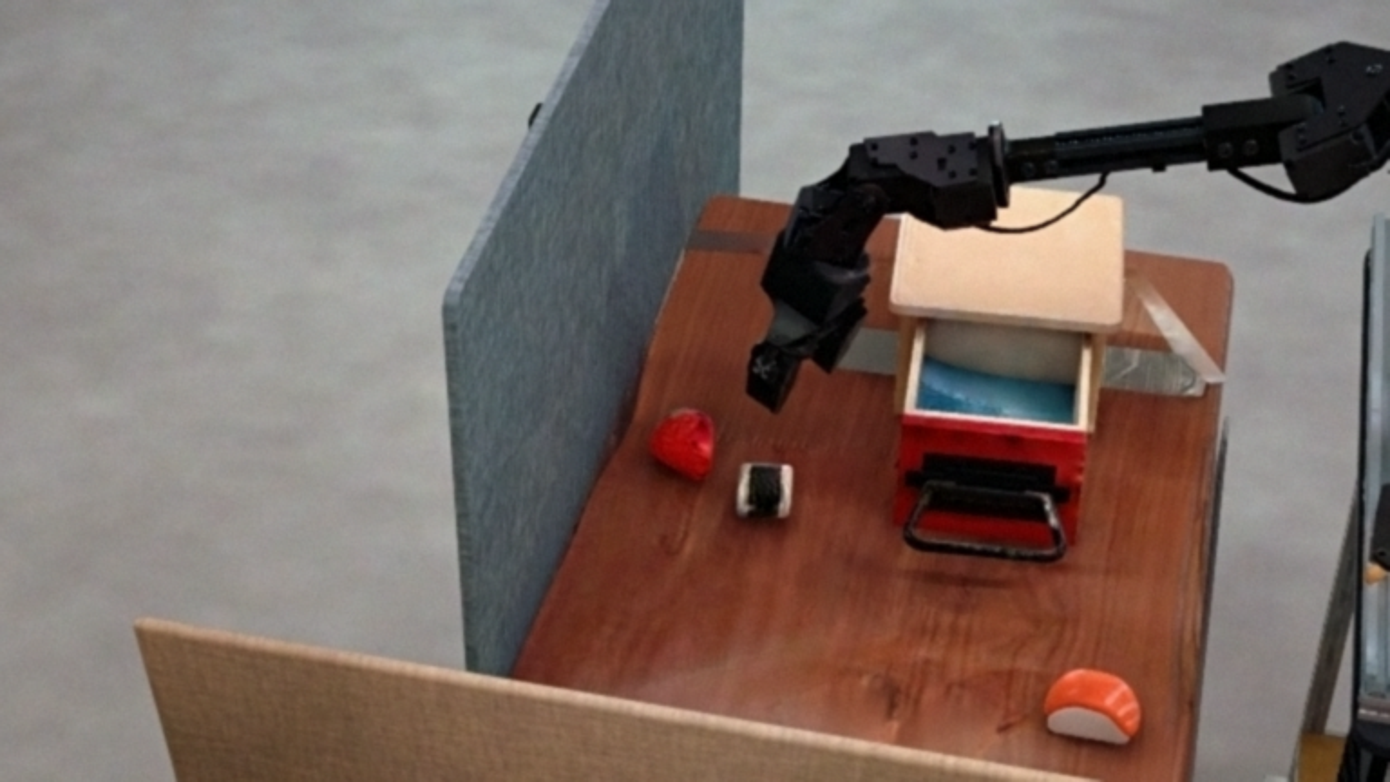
Tell me how far it is between the drawer located at x=976, y=495 and the red strawberry toy located at x=686, y=451. Answer in metres. Roughly is fine. Use a full sentence. The distance separating the drawer located at x=976, y=495 and the red strawberry toy located at x=686, y=451 is roughly 0.2m.
